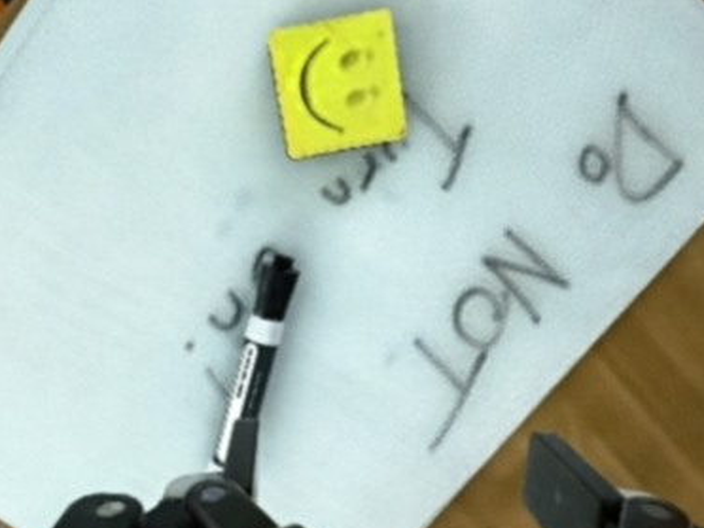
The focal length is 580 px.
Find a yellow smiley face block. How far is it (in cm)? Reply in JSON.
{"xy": [339, 65], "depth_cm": 23.5}
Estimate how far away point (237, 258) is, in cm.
27.1
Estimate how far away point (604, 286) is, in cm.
28.0
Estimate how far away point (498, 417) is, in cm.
29.2
